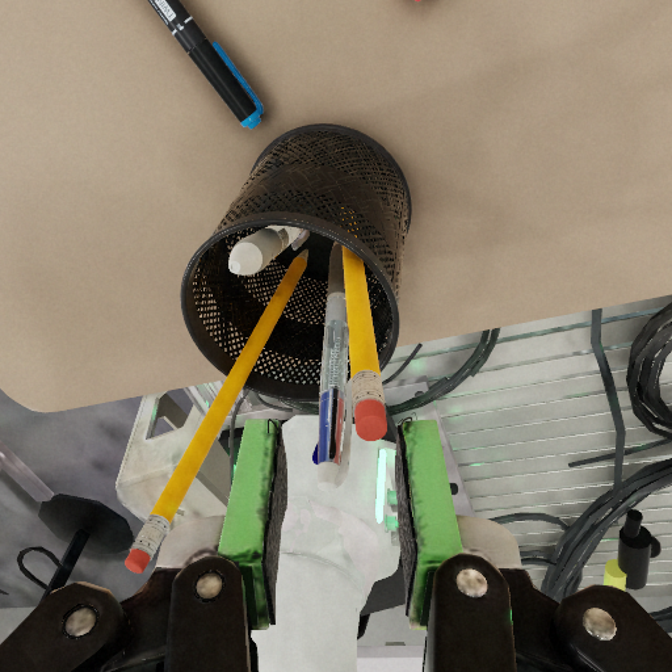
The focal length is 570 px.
the yellow pencil near (162, 521) vs the spot at (356, 626), which is further away
Tell me briefly.
Answer:
Farther: the spot at (356, 626)
depth of the spot at (365, 609)
(Unit: centimetres) Tell me briefly.
Answer:
Approximately 69.9 centimetres.
Is the spot at (542, 306) or the spot at (624, 150) the nearer one? Tell me briefly.
Answer:
Closer: the spot at (624, 150)
How far does the spot at (629, 227) lie from the point of view of this shot, in centimetres? Tell me briefly.
Answer:
Around 27.5 centimetres.
Estimate how far from the lens the spot at (307, 487) is. (Unit: centimetres) Answer in a sentence.
Answer:
Its depth is about 50.1 centimetres.
